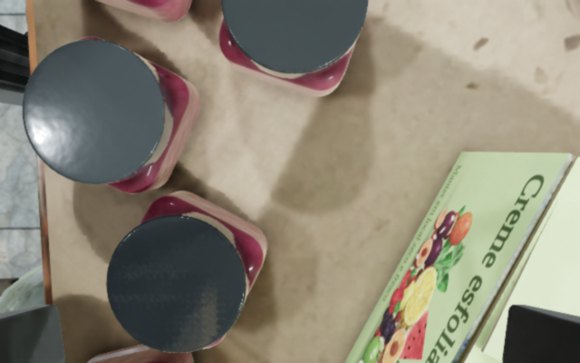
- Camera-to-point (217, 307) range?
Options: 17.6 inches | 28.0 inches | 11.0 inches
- 11.0 inches
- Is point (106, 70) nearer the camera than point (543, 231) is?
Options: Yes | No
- No
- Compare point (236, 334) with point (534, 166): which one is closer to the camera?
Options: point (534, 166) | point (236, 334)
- point (534, 166)
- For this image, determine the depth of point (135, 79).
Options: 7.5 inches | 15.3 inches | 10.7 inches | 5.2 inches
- 10.7 inches
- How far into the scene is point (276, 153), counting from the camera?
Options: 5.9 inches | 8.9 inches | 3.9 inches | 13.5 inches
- 13.5 inches
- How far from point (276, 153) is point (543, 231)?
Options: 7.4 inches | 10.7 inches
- 7.4 inches
